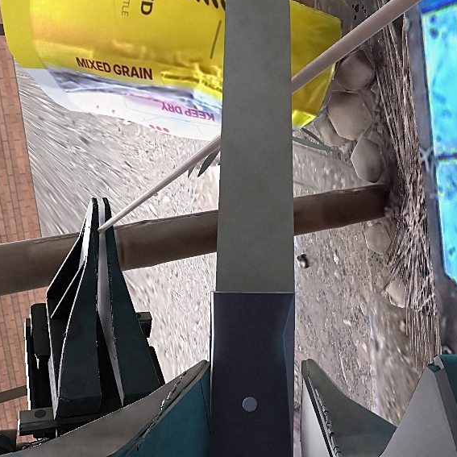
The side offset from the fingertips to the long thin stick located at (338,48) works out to 1.9 cm right.
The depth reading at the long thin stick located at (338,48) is 12.2 cm.
